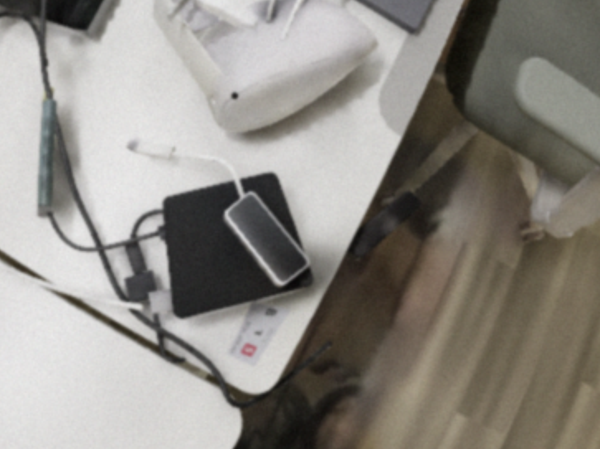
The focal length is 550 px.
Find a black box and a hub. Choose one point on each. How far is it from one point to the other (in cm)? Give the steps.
Black box: pixel (207, 253), depth ≈ 46.1 cm
Hub: pixel (265, 233), depth ≈ 44.6 cm
Offset across the image ≈ 5.1 cm
Depth offset = 46.1 − 44.6 = 1.5 cm
Total distance = √(offset across the image² + depth offset²) = √(5.1² + 1.5²) = 5.3 cm
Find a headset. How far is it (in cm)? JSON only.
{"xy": [230, 66], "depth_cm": 47.3}
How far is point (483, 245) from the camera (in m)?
1.283
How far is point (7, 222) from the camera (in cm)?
51.0
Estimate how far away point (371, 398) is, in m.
1.204
